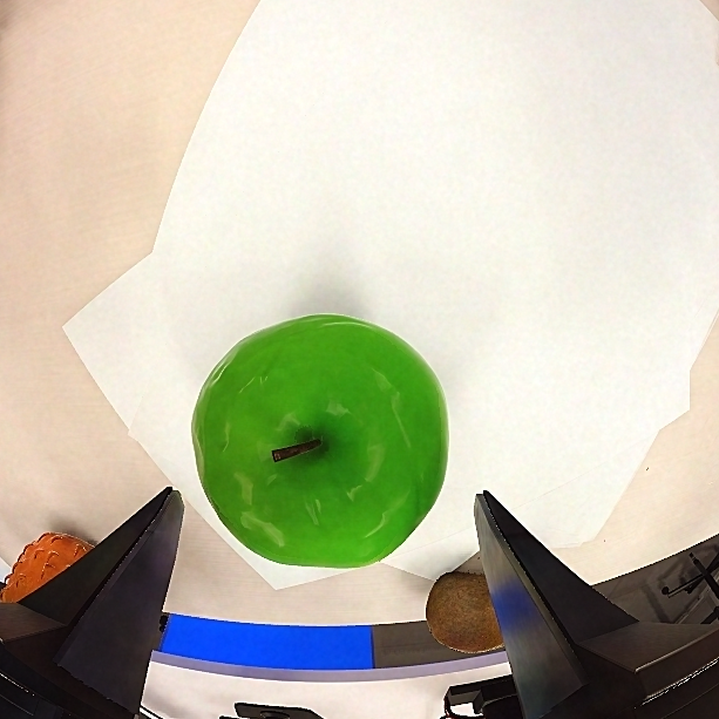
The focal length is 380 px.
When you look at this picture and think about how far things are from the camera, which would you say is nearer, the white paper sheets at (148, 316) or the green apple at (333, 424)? Should be the green apple.
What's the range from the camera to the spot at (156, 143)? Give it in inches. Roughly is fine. Estimated at 5 in.
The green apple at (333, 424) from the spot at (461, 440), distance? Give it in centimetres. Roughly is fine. About 10 cm, straight-line.
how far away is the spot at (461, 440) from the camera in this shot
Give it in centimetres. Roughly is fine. I'd say 18 cm.
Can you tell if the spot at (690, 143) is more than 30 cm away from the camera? No
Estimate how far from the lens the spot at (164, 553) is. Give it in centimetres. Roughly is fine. Approximately 9 cm.
